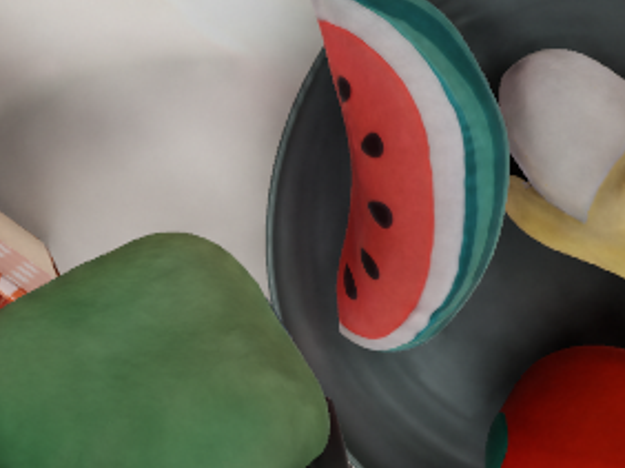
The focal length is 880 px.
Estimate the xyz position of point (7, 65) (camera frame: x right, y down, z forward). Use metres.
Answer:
(-0.115, -0.063, 0.321)

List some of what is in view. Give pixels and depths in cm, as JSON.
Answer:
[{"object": "green plush toy", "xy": [118, 411], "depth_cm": 13.7}, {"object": "watermelon slice plush toy", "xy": [444, 167], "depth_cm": 27.1}]

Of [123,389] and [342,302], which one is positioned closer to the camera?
[123,389]

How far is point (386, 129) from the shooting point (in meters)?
0.274

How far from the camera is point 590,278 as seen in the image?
35.2 cm

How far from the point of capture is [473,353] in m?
0.356

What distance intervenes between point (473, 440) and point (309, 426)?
9.16 inches

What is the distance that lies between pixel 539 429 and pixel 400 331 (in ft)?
0.175

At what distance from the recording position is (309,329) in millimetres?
333

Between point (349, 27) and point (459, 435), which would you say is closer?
point (349, 27)

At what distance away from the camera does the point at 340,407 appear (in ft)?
1.106

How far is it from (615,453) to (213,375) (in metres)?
0.191

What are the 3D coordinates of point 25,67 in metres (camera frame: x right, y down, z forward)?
(-0.109, -0.063, 0.321)

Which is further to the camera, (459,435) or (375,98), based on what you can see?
(459,435)

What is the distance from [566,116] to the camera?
0.954 ft

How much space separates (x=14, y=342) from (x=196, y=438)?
0.113ft

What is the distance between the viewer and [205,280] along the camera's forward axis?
6.02 inches

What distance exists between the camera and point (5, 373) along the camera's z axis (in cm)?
14.2
